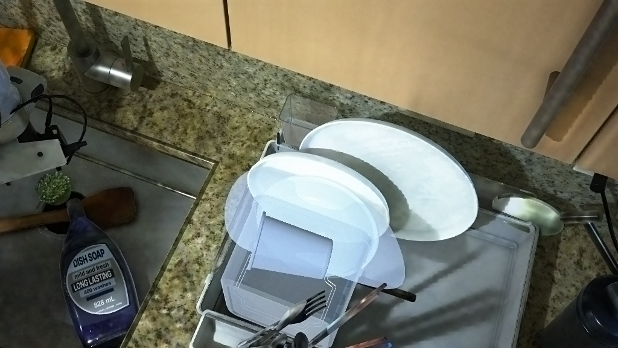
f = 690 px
Input: How far is the dark blue soap bottle at (108,315) located from the green round scrubber at (56,185)?
Output: 11.3 inches.
Input: The dark blue soap bottle at (108,315) and the point at (300,5): which one is nearer to the camera?
Output: The point at (300,5).
Input: What's the 3D distance the point at (560,191) to the point at (215,177)?
Output: 21.9 inches.
Input: Pick the farther one: the point at (560,191) or the green round scrubber at (56,185).
Output: The green round scrubber at (56,185).
Input: Which is closest to the camera between the point at (473,334) and the point at (9,258)?
Output: The point at (473,334).
